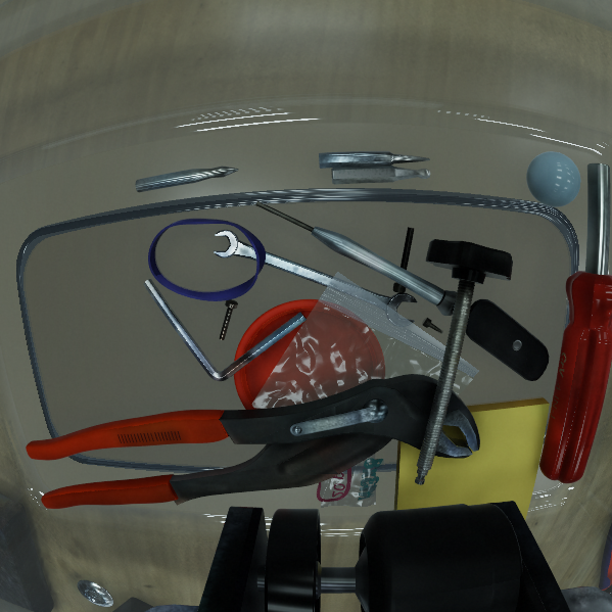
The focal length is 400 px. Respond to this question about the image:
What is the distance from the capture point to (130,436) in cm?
16.4

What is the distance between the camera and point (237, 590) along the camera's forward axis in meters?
0.053

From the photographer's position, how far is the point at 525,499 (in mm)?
169

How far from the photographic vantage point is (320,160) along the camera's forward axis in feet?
0.494

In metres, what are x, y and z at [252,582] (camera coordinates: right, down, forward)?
(-0.010, 0.050, 0.059)

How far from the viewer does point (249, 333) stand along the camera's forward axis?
0.163 meters

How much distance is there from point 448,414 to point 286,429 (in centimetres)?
6.8

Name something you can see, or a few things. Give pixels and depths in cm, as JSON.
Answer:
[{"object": "zip bag", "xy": [313, 366], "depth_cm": 16.4}, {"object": "pale blue ball", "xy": [560, 180], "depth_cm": 13.0}, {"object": "long thumb screw", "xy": [472, 271], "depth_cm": 13.9}, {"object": "red nut driver", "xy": [568, 417], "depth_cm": 15.0}]

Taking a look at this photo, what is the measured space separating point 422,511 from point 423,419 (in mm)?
93

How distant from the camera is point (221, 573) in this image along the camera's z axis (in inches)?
2.22

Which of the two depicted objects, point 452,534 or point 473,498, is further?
point 473,498

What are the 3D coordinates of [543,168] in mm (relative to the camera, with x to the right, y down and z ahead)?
(93, -58, 133)

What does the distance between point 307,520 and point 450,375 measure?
0.328 ft

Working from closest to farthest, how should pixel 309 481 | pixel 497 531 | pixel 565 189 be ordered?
pixel 497 531
pixel 565 189
pixel 309 481

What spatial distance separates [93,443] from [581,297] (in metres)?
0.235

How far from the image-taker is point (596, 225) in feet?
0.451

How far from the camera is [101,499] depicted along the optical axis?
0.174 m

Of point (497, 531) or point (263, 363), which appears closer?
point (497, 531)
